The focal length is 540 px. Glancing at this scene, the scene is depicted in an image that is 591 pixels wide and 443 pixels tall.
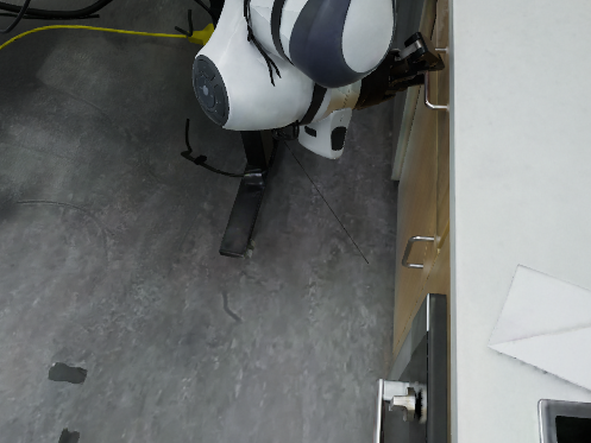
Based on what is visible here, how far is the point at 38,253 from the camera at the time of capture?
1.53 m

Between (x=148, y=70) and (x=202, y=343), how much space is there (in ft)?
3.14

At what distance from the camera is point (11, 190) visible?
1634 millimetres

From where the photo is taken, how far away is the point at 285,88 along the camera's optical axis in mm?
555

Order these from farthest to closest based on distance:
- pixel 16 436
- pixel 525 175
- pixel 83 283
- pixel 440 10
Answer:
pixel 83 283
pixel 16 436
pixel 440 10
pixel 525 175

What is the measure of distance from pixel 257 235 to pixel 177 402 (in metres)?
0.49

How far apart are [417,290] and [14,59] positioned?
5.434 feet

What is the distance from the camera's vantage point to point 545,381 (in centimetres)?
45.4

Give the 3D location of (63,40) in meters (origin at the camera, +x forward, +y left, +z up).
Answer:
(1.908, 0.794, 0.615)

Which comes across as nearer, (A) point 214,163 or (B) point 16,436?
(B) point 16,436

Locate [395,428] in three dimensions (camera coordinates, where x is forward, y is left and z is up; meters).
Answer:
(0.861, -0.165, -0.341)

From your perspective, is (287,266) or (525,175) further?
(287,266)

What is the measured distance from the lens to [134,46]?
187.5 centimetres

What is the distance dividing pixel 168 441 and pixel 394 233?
0.80 m

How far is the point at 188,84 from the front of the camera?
5.848ft

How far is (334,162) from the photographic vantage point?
63.38 inches

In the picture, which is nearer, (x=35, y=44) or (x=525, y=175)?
(x=525, y=175)

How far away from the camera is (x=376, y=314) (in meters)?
1.38

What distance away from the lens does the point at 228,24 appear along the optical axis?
1.718 ft

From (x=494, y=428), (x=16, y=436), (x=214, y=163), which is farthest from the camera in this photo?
(x=214, y=163)

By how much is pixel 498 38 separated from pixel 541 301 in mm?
321

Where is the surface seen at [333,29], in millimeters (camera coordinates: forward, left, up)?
(451, -31, 155)

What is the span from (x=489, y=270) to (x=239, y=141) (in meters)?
1.25
